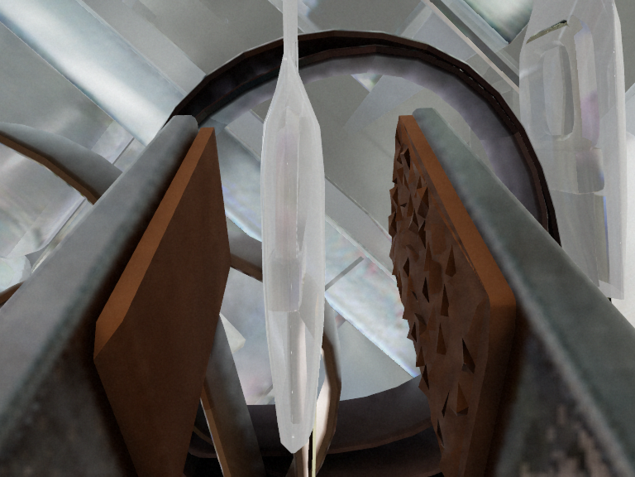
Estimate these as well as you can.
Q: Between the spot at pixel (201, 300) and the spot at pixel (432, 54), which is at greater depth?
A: The spot at pixel (432, 54).
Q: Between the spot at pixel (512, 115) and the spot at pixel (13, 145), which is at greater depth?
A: The spot at pixel (512, 115).
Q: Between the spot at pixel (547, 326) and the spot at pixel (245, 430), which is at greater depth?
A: The spot at pixel (245, 430).
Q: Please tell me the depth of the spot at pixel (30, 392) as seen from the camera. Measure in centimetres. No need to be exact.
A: 3 centimeters.
